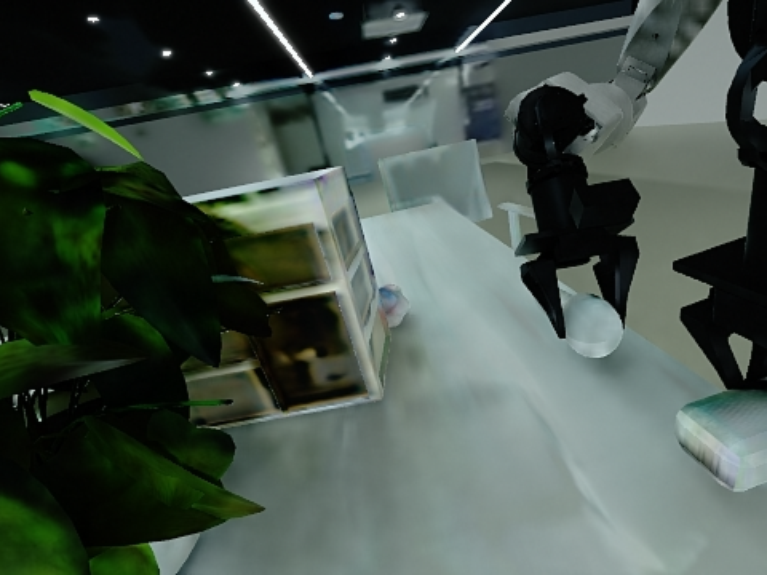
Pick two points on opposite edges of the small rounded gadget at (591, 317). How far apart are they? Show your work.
Actual size ~ 6.0 cm
Opposite edges: (588, 293), (597, 357)
Size in pixels = sqrt((597 - 588)**2 + (357 - 293)**2) = 65 px
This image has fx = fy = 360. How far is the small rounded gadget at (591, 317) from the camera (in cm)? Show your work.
Depth = focal length * actual size / size in pixels = 360 * 6.0 / 65 = 33.2 cm
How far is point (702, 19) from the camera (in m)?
0.56
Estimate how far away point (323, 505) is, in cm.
29.9
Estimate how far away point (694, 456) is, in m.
0.21
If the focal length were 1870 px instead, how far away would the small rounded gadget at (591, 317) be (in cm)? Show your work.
Depth = focal length * actual size / size in pixels = 1870 * 6.0 / 65 = 172.6 cm
